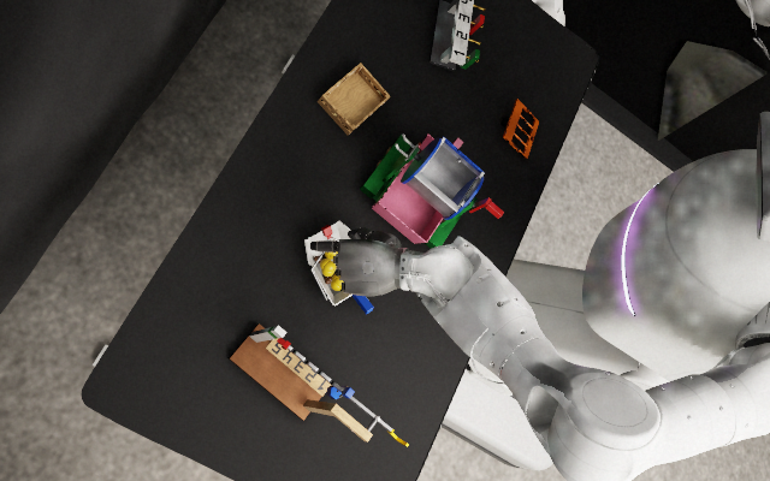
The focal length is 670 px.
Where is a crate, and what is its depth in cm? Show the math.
Position in the image: (355, 100)
Opposite edges: (332, 118), (375, 79)
Size in the image = √((375 - 332)² + (118 - 79)²) = 58 px
True size ≈ 11.8 cm
Distance from the camera = focal length · true size / size in the image = 670 · 11.8 / 58 = 136.3 cm
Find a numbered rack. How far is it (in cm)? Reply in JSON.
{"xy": [449, 19], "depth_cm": 145.1}
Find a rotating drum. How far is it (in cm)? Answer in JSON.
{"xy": [446, 173], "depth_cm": 128.7}
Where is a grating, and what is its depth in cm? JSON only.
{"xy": [508, 132], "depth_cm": 142.7}
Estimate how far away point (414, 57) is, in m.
1.41
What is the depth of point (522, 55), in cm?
152.2
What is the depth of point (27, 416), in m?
1.70
